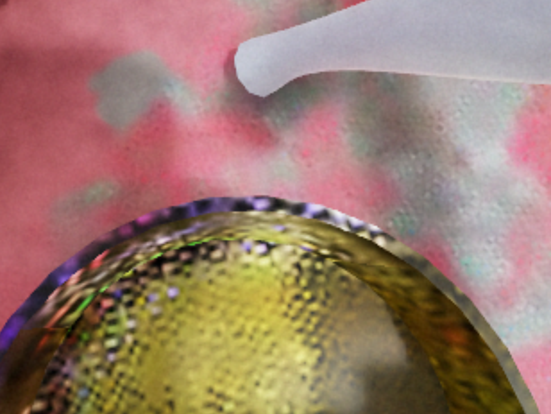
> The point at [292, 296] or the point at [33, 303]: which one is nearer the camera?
point at [33, 303]
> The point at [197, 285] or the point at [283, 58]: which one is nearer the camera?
point at [197, 285]
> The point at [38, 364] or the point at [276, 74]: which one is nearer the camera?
point at [38, 364]
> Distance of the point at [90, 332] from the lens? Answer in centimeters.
8.9
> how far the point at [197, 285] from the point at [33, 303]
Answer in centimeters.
3.1
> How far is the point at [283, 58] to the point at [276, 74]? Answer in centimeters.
0.7
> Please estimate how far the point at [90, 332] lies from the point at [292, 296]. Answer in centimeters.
3.5
